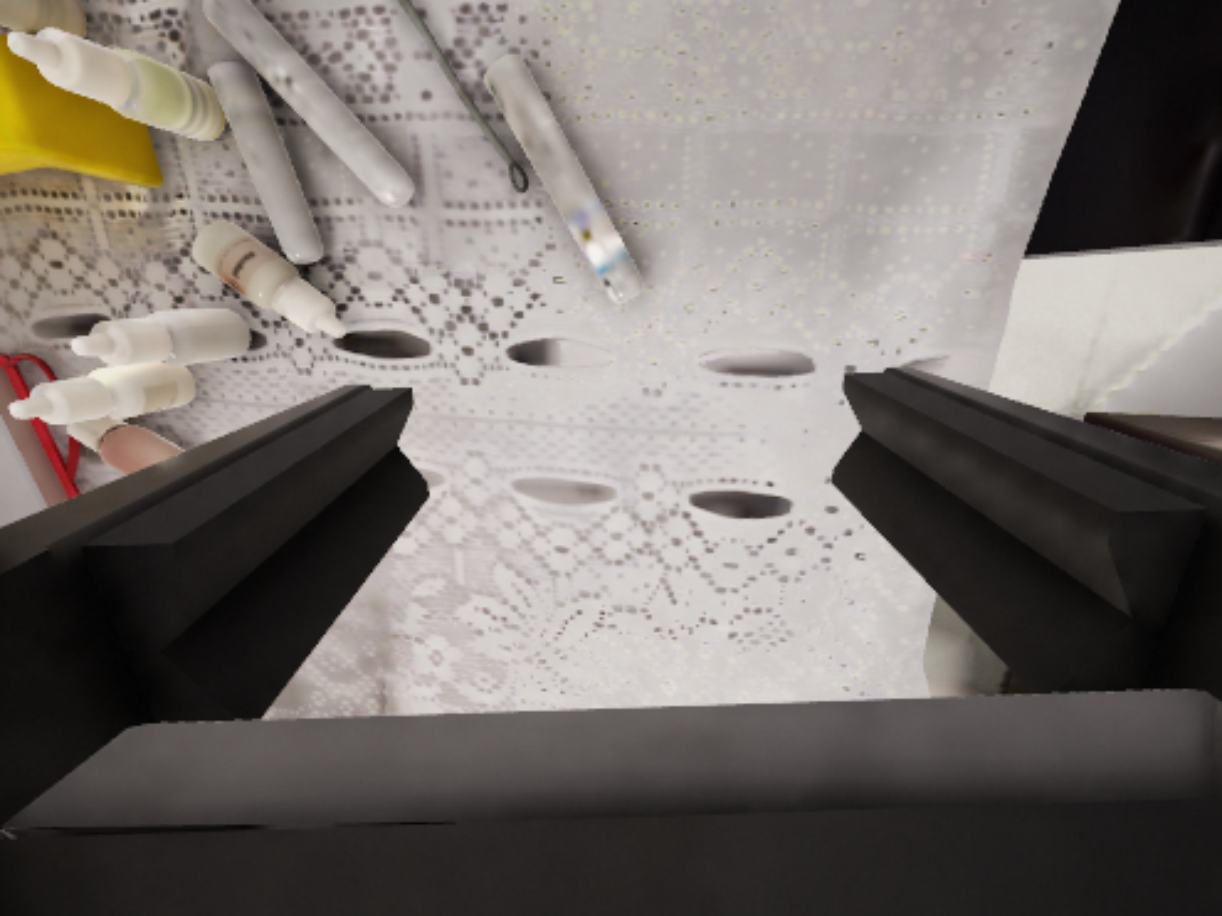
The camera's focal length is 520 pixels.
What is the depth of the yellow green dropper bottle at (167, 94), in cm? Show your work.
True size ≈ 2.4 cm
Edge pixels: (156, 128), (176, 69)
Size in pixels = √((176 - 156)² + (128 - 69)²) = 62 px
Distance from the camera = focal length · true size / size in pixels = 520 · 2.4 / 62 = 20.1 cm
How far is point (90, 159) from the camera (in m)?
0.211
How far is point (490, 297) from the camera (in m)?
0.234
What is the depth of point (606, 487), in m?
0.252
